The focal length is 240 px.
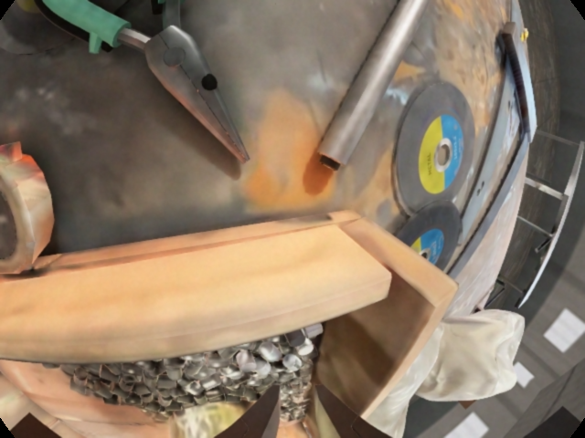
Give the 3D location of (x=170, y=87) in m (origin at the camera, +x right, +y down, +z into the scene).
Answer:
(-0.041, -0.045, 0.067)

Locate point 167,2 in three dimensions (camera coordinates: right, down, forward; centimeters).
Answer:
(-4.2, -7.4, 5.1)

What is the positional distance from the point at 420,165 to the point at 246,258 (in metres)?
0.120

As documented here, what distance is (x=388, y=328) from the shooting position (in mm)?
91

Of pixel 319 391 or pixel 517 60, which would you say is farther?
pixel 517 60

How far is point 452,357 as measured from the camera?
0.218 m

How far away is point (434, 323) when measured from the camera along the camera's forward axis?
0.077m

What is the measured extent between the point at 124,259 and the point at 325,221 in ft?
0.305

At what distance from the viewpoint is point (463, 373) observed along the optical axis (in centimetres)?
19.3

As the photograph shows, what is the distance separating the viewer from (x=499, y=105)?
5.89 inches

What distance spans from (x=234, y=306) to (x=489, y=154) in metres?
0.239

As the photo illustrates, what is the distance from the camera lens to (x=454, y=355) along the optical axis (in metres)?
0.217

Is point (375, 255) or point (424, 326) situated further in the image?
point (375, 255)

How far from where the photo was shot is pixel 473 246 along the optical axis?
0.220m

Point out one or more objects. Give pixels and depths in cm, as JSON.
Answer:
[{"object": "metal pellet", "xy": [270, 356], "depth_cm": 11.4}, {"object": "green handled pliers", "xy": [102, 30], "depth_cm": 4.5}, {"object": "grey steel flat bar", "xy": [503, 92], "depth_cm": 14.6}, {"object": "grey metal rod", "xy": [379, 71], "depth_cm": 8.8}, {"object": "cutting disc", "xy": [441, 114], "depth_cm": 12.7}]

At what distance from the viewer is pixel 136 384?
0.109 m

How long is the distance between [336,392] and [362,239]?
0.126 m

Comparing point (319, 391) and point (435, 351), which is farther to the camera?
point (435, 351)
